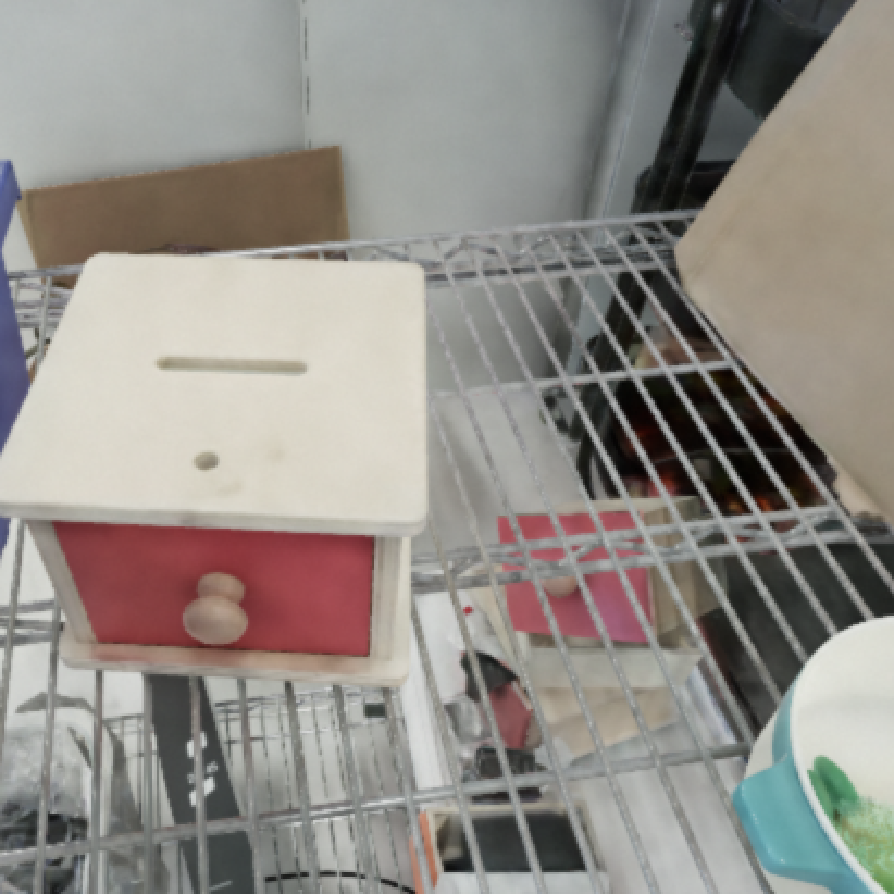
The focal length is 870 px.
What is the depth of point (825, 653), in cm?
30.6
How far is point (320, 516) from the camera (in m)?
0.287
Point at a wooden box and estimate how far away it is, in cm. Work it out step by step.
Location: (299, 505)
Edges: (2, 452), (428, 477)
Size in the image = √((428 - 2)² + (477 - 452)²) = 427 px
Physical size ≈ 15.0 cm
Depth = focal length × physical size / size in the image = 870 × 15.0 / 427 = 30.6 cm
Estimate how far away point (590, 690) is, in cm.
72.9
